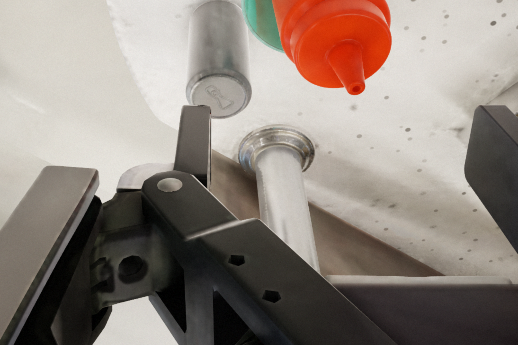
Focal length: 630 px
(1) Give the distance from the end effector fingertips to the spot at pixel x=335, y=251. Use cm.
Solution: 22.0 centimetres from the fingertips.
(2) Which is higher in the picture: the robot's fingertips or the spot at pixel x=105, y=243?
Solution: The robot's fingertips are higher in the picture.
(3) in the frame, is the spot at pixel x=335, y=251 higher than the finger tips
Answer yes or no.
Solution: No.
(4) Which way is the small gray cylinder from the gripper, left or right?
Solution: Left, I think.
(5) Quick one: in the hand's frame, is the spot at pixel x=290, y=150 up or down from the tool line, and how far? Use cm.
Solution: Go 9.1 centimetres down.
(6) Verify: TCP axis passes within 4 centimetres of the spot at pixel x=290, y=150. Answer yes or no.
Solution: no
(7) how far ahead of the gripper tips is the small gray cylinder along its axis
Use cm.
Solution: Around 9.4 centimetres forward.
